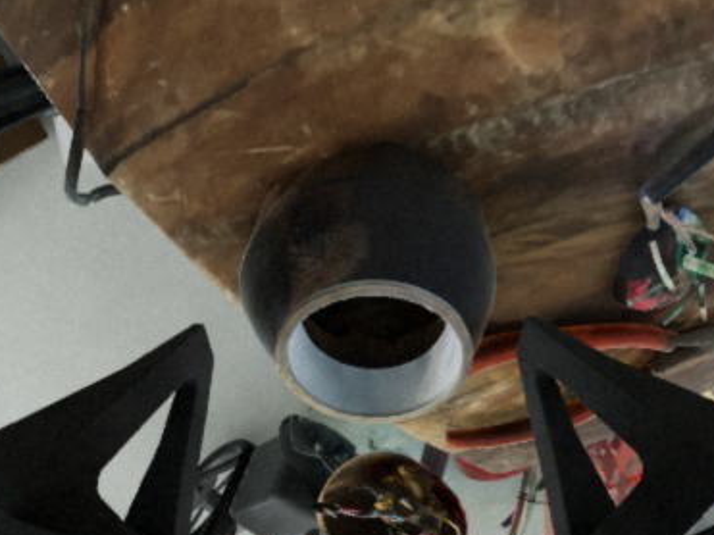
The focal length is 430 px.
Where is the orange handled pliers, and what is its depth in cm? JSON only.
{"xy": [657, 339], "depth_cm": 16.3}
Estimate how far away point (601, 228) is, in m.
0.147
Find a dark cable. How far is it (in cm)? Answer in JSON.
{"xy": [79, 129], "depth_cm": 11.5}
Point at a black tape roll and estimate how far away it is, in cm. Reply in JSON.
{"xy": [357, 220], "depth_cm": 10.4}
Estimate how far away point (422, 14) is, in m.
0.110
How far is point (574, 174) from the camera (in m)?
0.136
